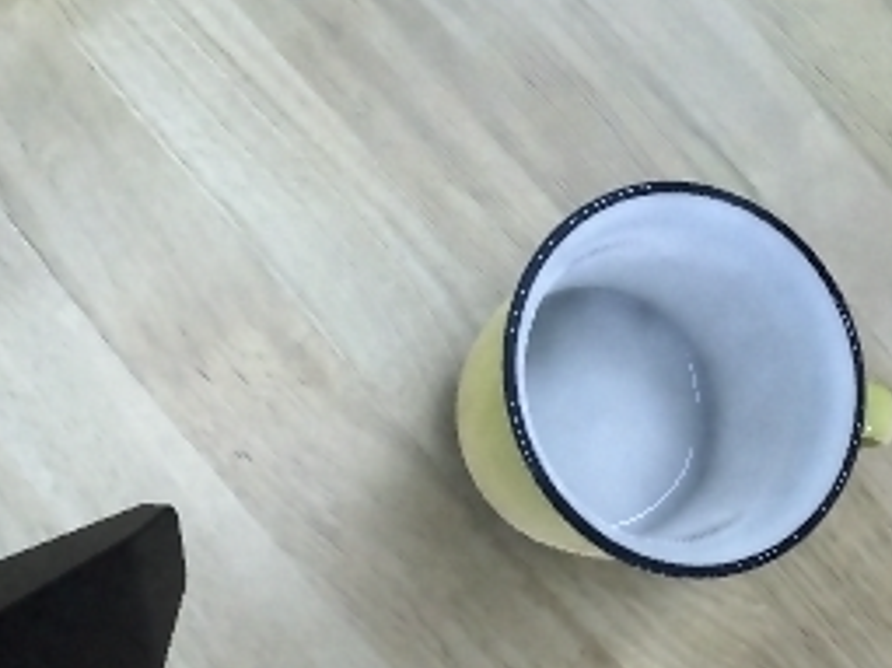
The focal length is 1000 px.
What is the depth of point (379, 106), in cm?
31.7
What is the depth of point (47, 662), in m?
0.077
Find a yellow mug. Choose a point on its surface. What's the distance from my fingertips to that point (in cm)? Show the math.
Where the fingertips would meet: pixel (555, 552), depth ≈ 11.1 cm
Yellow mug: pixel (613, 431), depth ≈ 30.4 cm
Ahead = object depth - fingertip depth = 30.4 - 11.1 = 19.3 cm
Right of the fingertips ≈ 2.6 cm
Down from the fingertips ≈ 0.3 cm
Total distance = sqrt(ahead^2 + right^2 + down^2) = sqrt(19.3^2 + 2.6^2 + 0.3^2) = 19.5 cm
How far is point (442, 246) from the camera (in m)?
0.313
